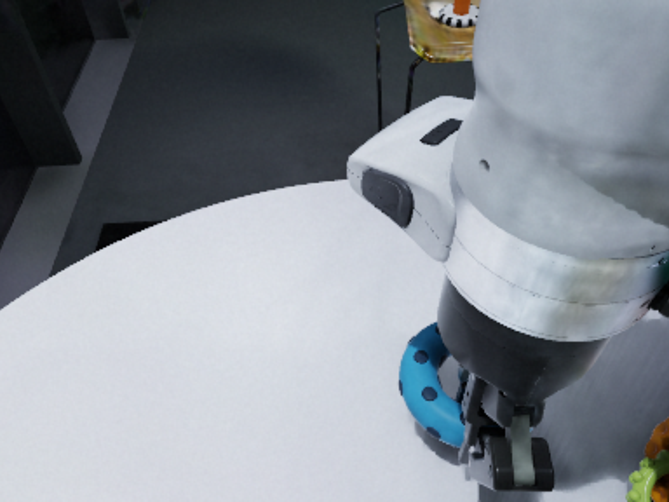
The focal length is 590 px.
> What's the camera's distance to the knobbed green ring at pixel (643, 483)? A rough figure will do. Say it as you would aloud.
fifteen inches
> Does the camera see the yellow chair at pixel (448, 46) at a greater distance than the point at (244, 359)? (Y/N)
Y
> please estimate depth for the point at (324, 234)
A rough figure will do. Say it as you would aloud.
twenty-two inches
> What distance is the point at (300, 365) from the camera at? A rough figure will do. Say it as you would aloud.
nineteen inches
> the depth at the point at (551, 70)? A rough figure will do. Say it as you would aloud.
six inches
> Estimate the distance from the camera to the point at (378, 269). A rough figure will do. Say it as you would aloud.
twenty-one inches
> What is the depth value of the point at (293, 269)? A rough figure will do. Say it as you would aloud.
twenty-one inches
